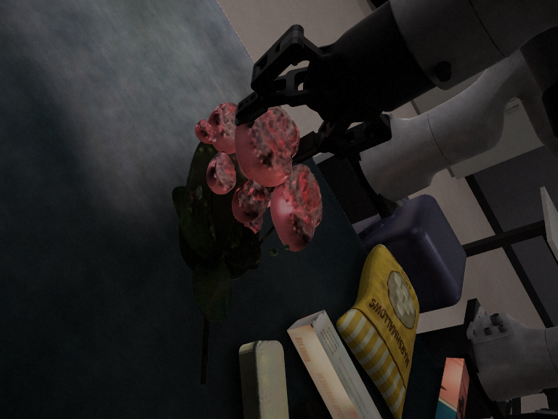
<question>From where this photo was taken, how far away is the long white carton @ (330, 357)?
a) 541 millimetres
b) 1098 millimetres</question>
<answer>a</answer>
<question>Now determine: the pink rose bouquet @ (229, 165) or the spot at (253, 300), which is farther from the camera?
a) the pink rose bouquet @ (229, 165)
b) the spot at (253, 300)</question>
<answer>b</answer>
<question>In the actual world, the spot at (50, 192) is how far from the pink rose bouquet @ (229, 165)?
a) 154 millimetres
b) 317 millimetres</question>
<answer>a</answer>
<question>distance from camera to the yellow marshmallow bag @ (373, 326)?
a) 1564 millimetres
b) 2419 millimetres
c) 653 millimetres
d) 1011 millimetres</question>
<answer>c</answer>
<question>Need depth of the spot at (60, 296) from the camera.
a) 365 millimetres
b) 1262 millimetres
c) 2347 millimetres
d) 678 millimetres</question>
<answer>a</answer>
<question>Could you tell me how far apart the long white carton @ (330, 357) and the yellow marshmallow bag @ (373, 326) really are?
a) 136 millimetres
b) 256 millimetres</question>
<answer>a</answer>
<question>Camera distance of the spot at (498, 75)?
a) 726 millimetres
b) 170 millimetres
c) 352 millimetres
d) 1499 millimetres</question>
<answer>a</answer>
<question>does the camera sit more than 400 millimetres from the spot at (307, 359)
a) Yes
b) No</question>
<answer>a</answer>
